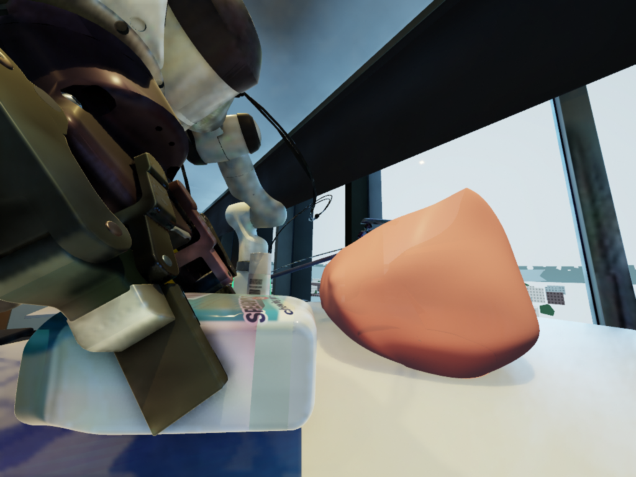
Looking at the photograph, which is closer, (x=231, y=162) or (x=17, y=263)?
(x=17, y=263)

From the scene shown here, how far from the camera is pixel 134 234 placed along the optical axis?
6.8 cm

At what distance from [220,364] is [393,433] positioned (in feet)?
0.316

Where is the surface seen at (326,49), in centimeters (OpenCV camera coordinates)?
(5.6, -126.9, 138.7)

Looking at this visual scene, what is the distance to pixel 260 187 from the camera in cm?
76.4

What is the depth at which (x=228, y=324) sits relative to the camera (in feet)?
0.234

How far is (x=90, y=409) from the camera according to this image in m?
0.065

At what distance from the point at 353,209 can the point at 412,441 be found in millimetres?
1360

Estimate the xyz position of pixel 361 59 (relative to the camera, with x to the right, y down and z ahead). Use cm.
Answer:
(30.7, -125.2, 144.5)

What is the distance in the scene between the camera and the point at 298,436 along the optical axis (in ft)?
0.326

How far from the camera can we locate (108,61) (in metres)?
0.091

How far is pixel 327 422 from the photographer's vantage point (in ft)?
0.358

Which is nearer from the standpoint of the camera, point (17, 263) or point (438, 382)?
point (17, 263)

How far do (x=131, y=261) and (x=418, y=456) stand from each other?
0.447 feet

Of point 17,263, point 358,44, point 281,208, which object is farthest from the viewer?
point 358,44

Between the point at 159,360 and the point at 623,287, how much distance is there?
1054mm

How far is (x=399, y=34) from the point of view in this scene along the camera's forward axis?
1.269 metres
